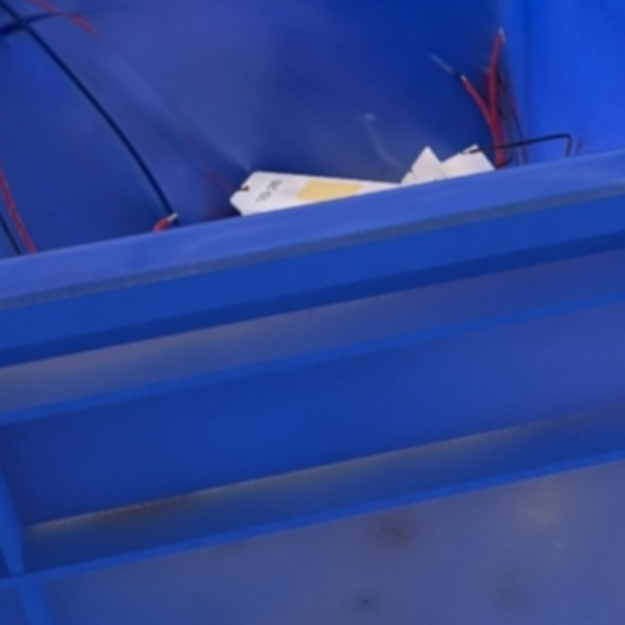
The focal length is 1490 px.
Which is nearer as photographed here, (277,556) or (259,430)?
(259,430)

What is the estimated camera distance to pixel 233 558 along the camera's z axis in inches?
15.59

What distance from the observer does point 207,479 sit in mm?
380

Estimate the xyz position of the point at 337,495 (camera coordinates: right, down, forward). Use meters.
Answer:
(0.006, 0.046, 0.373)

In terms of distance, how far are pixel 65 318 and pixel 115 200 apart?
415 millimetres

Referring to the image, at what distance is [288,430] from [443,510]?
0.174 ft

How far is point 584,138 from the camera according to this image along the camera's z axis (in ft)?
2.058

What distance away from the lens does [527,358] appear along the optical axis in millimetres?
378

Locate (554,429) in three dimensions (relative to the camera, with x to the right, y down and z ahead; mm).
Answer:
(63, 30, 386)

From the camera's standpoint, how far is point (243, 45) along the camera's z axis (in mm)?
710

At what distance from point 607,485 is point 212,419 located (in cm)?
11.4

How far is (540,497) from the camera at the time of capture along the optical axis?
40.4cm

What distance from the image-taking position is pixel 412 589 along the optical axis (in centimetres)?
41.4

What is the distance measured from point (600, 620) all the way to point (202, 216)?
0.367 m

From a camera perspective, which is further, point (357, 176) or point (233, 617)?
point (357, 176)

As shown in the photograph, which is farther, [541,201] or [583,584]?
[583,584]

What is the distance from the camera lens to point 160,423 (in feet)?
1.206
